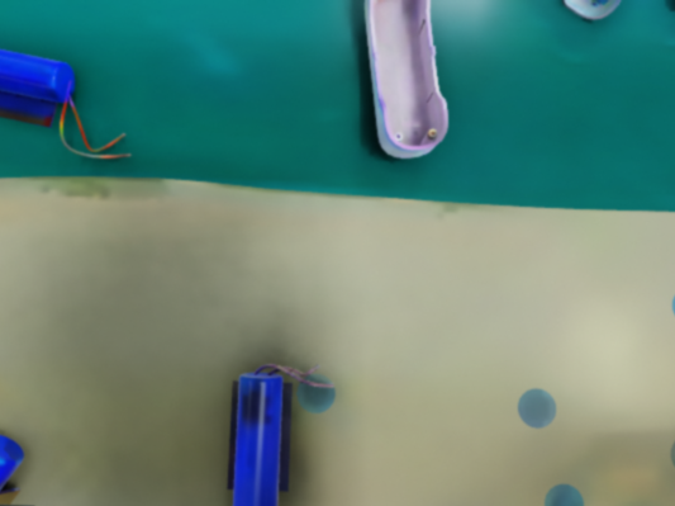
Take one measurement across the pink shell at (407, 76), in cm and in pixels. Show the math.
True size ≈ 2.8 cm
Edge pixels: (372, 80), (436, 73)
Size in the image = √((436 − 372)² + (80 − 73)²) = 64 px
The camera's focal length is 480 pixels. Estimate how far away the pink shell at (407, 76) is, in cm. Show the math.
Depth = focal length × true size ÷ size in the image = 480 × 2.8 ÷ 64 = 21.0 cm
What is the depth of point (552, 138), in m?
0.238
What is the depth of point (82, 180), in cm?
22.3
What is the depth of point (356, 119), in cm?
23.8
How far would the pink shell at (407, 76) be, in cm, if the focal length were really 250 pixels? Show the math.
Depth = focal length × true size ÷ size in the image = 250 × 2.8 ÷ 64 = 10.9 cm
